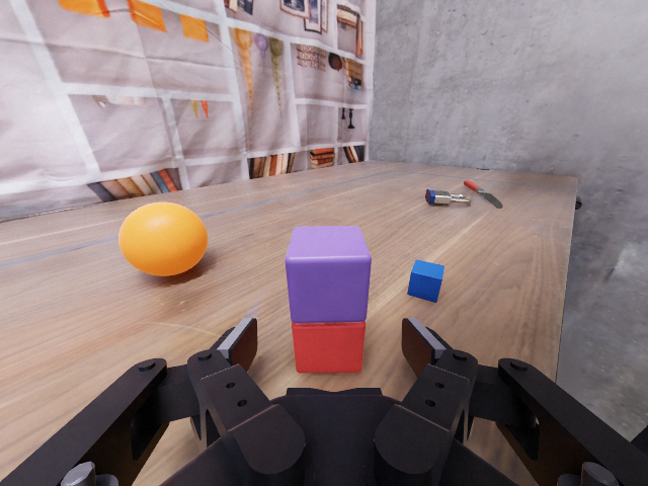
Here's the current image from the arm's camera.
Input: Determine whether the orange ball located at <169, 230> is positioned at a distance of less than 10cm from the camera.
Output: No.
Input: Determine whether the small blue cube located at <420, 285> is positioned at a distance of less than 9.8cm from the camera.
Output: No.
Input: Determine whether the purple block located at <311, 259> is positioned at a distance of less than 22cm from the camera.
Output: Yes.
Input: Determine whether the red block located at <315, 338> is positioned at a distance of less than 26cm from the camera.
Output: Yes.
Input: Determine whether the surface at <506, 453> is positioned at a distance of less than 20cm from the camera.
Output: Yes.
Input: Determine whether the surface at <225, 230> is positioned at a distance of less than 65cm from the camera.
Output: Yes.
